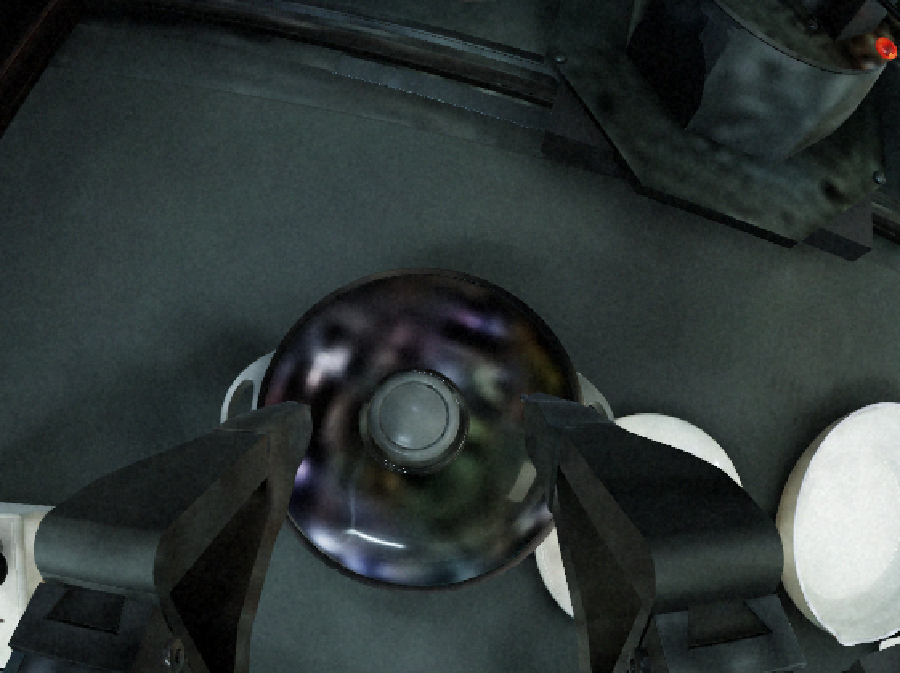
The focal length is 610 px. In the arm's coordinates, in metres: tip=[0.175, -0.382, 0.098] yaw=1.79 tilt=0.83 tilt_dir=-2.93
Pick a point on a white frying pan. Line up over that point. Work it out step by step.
White frying pan: at (868, 468)
Going straight down, the gripper lands at: (417, 417)
Error right in the picture ≈ 0.233 m
Error up in the picture ≈ -0.028 m
Picture right, in the arm's axes = (cos(yaw), sin(yaw)) = (cos(1.79), sin(1.79)) = (-0.217, 0.976)
Picture up, in the arm's axes = (-sin(yaw), cos(yaw)) = (-0.976, -0.217)
Move = error right × picture right + error up × picture up = 0.233 × (-0.217, 0.976) + (-0.028) × (-0.976, -0.217) = (-0.023, 0.233) m
Goal = tip + move = (0.175, -0.382) + (-0.023, 0.233) = (0.152, -0.149) m
Distance to move = √((-0.023)² + 0.233²) = 0.234 m
Already lined up (within 0.02 m)? 0.234 ≥ 0.02, so no
